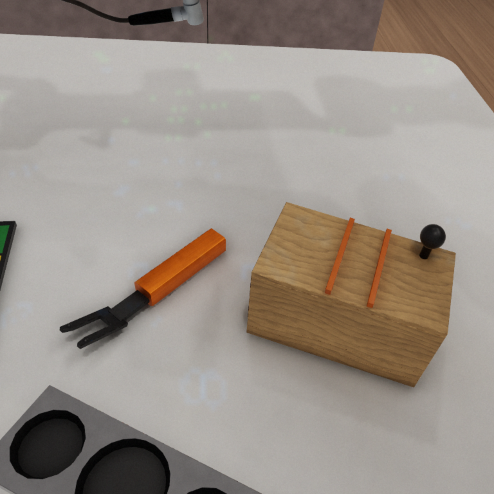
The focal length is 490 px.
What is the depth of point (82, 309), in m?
0.274
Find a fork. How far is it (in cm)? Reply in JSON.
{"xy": [207, 249], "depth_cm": 29.9}
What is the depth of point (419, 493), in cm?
23.3
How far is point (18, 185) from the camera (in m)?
0.332
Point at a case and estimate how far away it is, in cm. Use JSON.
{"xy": [361, 323], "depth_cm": 24.2}
